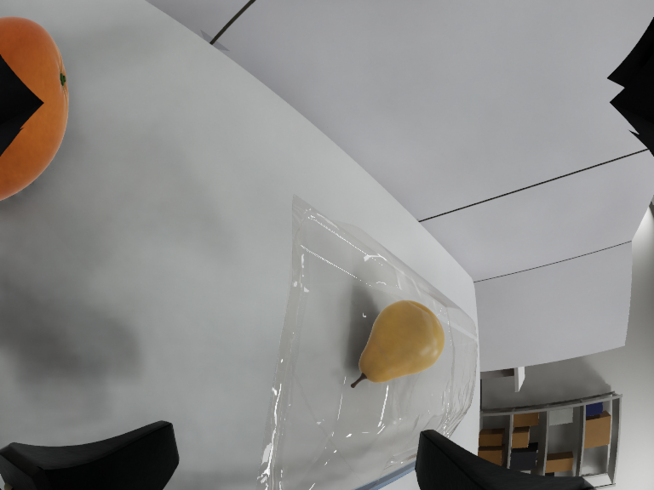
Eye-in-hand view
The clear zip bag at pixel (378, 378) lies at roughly 0.153 m from the camera.
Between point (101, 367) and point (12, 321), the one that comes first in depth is point (12, 321).
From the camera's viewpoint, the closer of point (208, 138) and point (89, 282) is point (89, 282).
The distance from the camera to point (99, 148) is 0.132 m.
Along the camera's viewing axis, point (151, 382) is 0.129 m out.
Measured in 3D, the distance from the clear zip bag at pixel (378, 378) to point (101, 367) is 0.147 m.
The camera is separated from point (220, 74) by 0.217 m.
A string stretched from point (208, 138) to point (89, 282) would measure 0.129 m.
